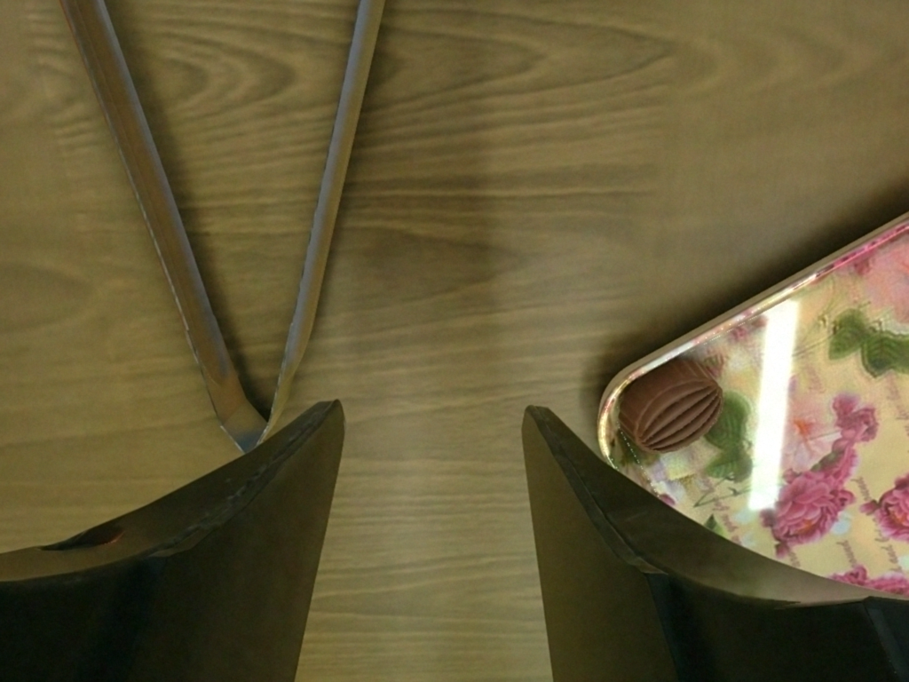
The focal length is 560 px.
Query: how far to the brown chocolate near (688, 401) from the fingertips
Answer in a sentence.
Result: I estimate 99mm.
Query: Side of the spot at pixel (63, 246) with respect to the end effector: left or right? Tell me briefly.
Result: My answer: left.
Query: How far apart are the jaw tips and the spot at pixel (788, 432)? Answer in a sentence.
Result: The fingertips are 152mm from the spot at pixel (788, 432).
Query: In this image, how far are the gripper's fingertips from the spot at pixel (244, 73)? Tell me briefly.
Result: Around 132mm, I'd say.
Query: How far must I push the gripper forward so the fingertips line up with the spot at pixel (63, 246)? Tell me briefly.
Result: Close to 75mm.
